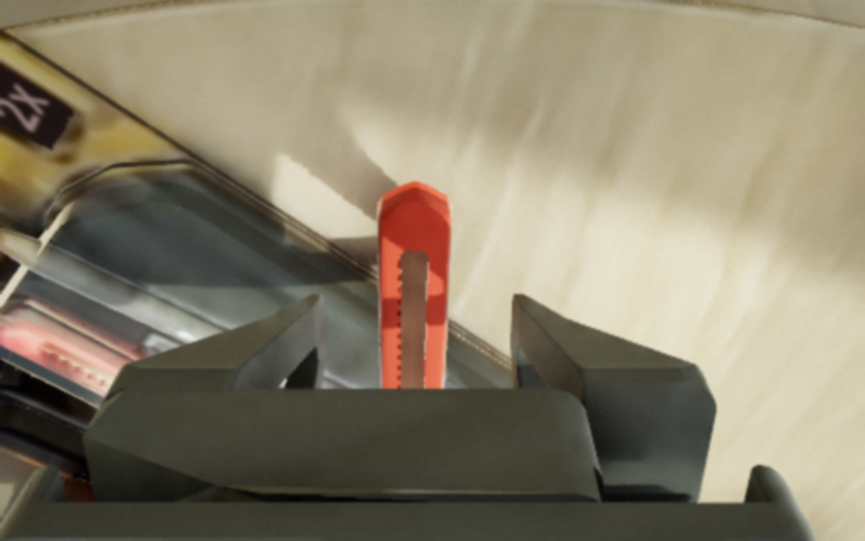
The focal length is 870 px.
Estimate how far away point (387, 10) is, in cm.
18.0
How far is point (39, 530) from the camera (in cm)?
10.3
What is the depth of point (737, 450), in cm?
28.7
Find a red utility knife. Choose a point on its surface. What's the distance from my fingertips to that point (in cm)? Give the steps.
Where the fingertips would meet: pixel (418, 317), depth ≈ 20.7 cm
Red utility knife: pixel (424, 229), depth ≈ 19.4 cm
Forward = object depth - fingertip depth = 19.4 - 20.7 = -1.3 cm
Right of the fingertips ≈ 0.2 cm
Down from the fingertips ≈ -2.1 cm
Total distance = √(forward² + right² + down²) = √((-1.3)² + 0.2² + (-2.1)²) = 2.5 cm
